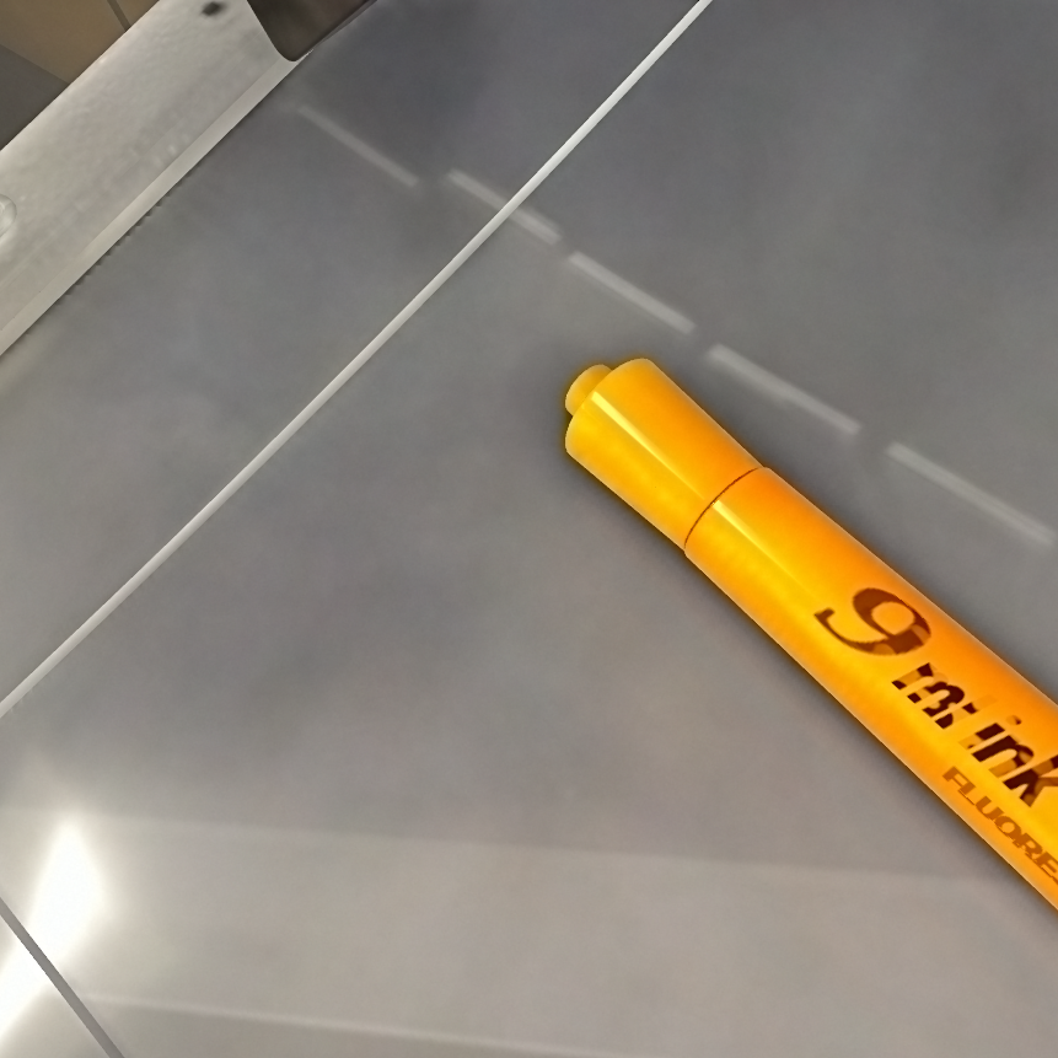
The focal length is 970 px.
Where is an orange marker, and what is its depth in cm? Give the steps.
Pixel: (963, 705)
Endpoints: (875, 736), (971, 634)
Apparent size = sqrt((971 - 875)^2 + (736 - 634)^2) = 140 px
Real size ≈ 1.7 cm
Depth = focal length * real size / apparent size = 970 * 1.7 / 140 = 11.8 cm
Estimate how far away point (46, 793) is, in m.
0.153
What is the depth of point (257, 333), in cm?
17.6
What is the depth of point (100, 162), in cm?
18.2
